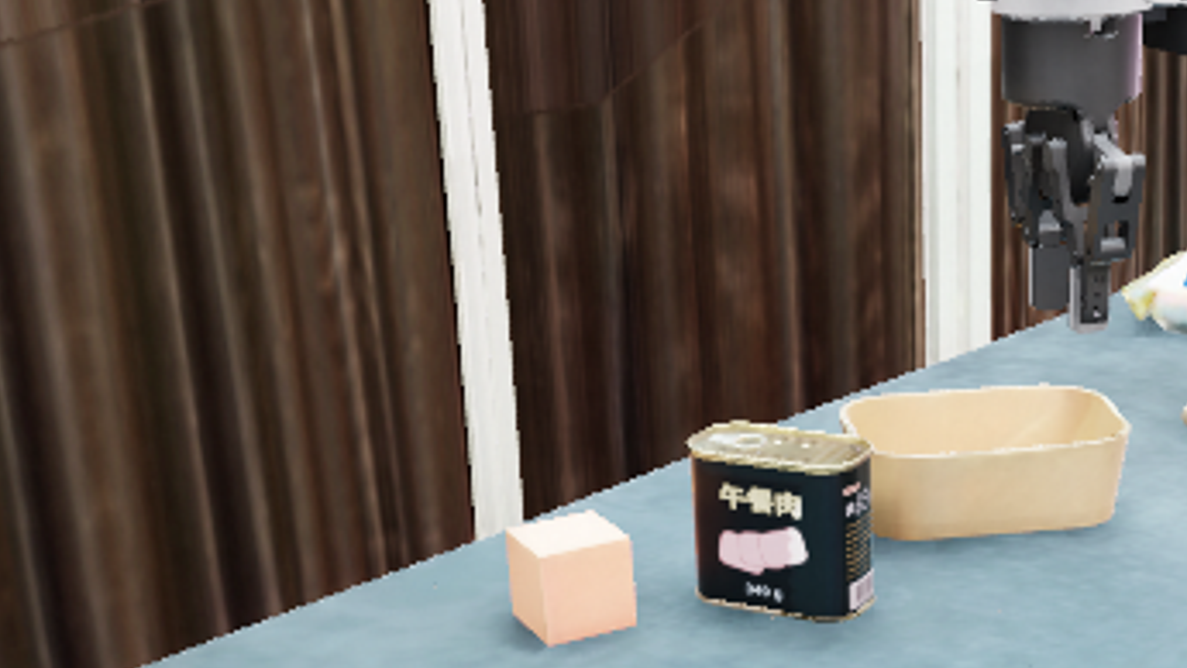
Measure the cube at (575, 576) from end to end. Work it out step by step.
Physical span ≈ 6.7 cm
Edges: (513, 590), (632, 564)
Span in the image = √((632 - 513)² + (590 - 564)²) = 122 px
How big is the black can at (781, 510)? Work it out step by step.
Physical span ≈ 10.2 cm
Edges: (781, 427), (781, 615)
Span in the image = 615 - 427 = 188 px
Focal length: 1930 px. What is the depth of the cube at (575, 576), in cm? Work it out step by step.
Distance from the camera = focal length × physical span / span in the image = 1930 × 6.7 / 122 = 106.0 cm
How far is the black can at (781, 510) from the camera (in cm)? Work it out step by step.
Distance from the camera = focal length × physical span / span in the image = 1930 × 10.2 / 188 = 104.7 cm
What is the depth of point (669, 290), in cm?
161.9
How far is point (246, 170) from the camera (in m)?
1.099
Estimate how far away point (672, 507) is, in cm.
118.7
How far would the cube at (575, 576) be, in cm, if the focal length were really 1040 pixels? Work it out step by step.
Distance from the camera = focal length × physical span / span in the image = 1040 × 6.7 / 122 = 57.1 cm
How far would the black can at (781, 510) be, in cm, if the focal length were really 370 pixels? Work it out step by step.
Distance from the camera = focal length × physical span / span in the image = 370 × 10.2 / 188 = 20.1 cm
